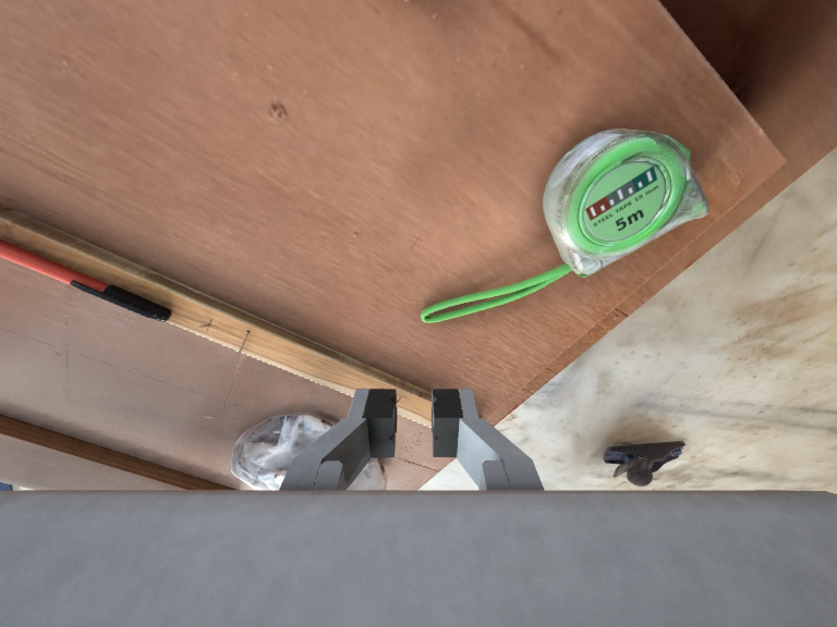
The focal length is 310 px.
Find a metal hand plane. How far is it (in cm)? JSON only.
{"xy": [643, 457], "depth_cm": 52.5}
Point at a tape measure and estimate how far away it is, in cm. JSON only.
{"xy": [640, 187], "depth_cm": 15.2}
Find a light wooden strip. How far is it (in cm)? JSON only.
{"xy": [38, 237], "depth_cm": 18.0}
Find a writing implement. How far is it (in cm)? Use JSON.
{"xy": [118, 298], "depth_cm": 19.2}
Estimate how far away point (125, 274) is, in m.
0.19
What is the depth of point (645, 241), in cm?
16.7
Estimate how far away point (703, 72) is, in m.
0.15
